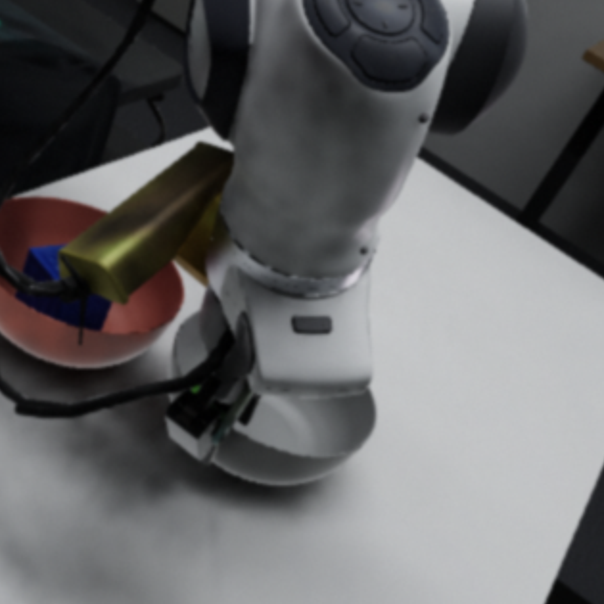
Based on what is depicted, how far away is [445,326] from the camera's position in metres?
1.07

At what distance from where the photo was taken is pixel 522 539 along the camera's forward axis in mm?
827

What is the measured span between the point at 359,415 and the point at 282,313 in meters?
0.30

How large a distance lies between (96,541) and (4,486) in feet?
0.24

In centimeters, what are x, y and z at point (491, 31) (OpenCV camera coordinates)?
(9.8, -13.9, 52.1)

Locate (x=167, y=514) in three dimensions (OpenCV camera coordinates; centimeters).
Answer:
(-9.7, 15.3, 67.2)

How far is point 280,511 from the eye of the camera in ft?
2.38

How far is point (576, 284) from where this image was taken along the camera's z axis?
4.348 feet

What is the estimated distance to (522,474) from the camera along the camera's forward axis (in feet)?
2.98

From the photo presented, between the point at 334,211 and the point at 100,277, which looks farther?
the point at 100,277

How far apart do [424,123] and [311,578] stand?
37.3cm

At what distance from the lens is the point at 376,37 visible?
417 mm

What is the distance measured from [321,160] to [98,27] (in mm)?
877

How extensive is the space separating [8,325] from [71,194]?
11.29 inches

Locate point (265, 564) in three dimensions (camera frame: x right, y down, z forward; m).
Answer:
(-0.026, 0.190, 0.674)

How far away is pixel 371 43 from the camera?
415 mm

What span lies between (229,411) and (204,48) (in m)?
0.23

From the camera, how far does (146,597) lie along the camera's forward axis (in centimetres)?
60.6

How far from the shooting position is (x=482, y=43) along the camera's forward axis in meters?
0.52
